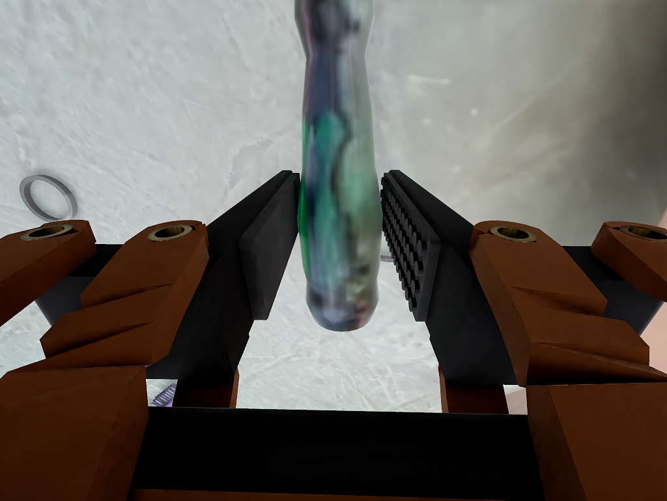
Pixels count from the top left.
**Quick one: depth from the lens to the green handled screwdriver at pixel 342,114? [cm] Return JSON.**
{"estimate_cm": 7.8}

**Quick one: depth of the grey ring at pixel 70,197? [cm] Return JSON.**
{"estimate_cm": 16.1}

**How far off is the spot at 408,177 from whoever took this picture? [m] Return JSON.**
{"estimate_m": 0.092}

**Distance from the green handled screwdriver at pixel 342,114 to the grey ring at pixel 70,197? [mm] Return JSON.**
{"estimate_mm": 182}

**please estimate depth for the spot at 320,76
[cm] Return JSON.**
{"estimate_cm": 7.6}

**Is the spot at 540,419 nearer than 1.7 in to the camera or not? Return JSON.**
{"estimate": true}

